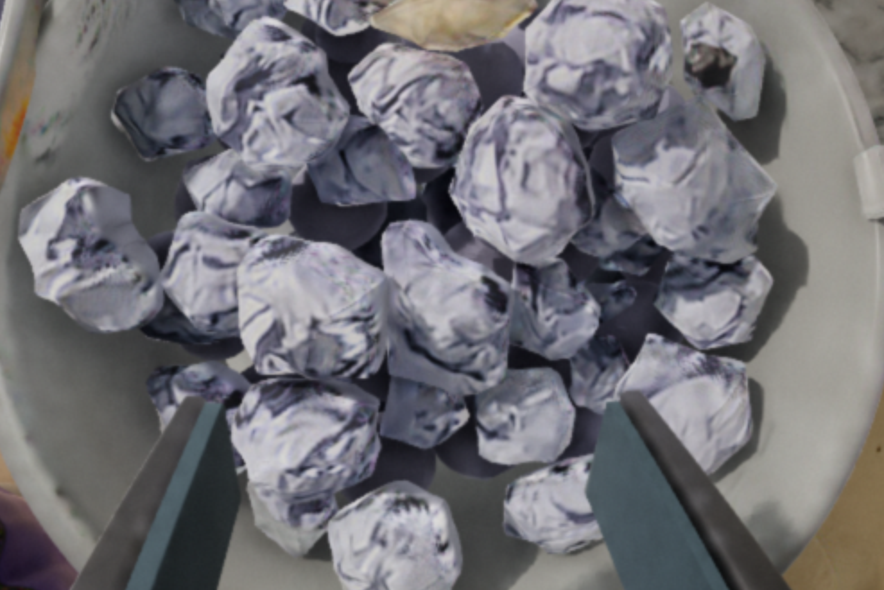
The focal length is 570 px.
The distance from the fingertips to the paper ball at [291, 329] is 0.058 m.
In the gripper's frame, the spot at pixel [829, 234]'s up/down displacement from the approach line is 0.014 m up.
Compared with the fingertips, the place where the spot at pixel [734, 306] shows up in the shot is higher.
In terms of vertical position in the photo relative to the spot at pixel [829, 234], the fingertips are further down.
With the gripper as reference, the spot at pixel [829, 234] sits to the right.
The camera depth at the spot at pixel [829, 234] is 0.155 m.
